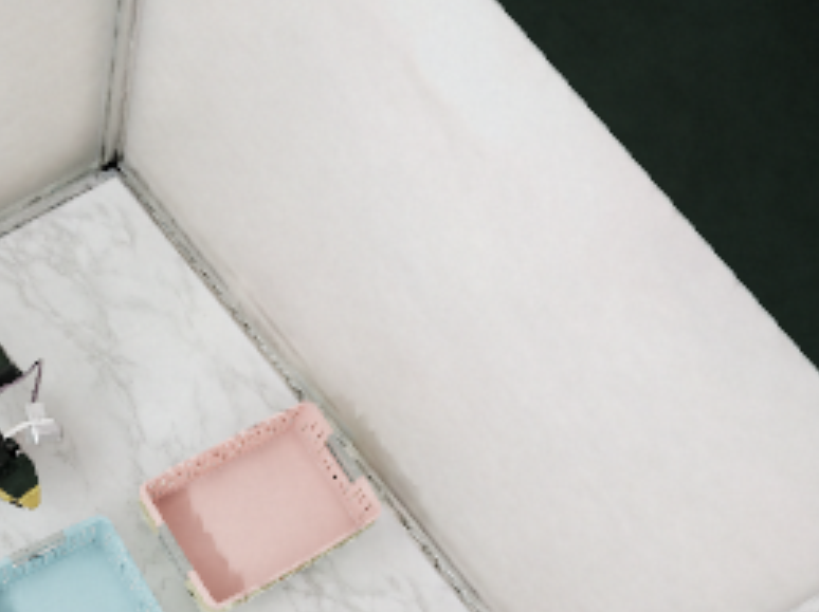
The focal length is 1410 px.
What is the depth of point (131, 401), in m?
2.166
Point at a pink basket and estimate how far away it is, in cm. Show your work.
Location: (252, 540)
Edges: (171, 551), (348, 453)
Apparent size = √((348 − 171)² + (551 − 453)²) = 202 px
Actual size ≈ 30.1 cm
Depth = focal length × actual size / apparent size = 1410 × 30.1 / 202 = 210.1 cm
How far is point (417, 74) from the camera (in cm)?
158.2
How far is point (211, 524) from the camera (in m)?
2.088
